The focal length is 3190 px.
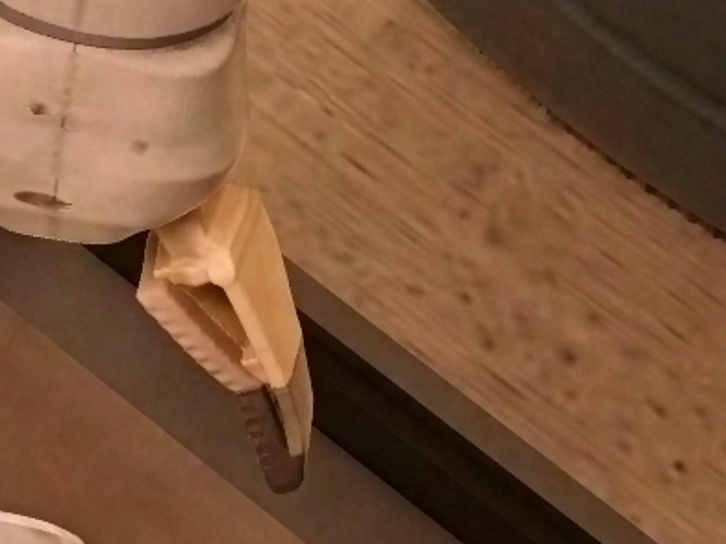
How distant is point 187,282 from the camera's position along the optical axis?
2.920ft

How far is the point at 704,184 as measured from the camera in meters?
1.951

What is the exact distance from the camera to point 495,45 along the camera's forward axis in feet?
6.556

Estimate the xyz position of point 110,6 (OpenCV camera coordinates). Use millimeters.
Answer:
(-65, -69, 825)

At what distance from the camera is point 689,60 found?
186.7 centimetres

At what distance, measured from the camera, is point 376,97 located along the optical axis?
205.4cm

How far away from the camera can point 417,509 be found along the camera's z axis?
176.6cm

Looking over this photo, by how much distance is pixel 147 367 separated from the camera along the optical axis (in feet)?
5.853

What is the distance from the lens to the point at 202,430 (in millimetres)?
1773

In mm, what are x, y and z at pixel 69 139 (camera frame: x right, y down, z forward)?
(-78, -35, 848)

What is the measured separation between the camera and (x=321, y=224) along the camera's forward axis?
2017 millimetres
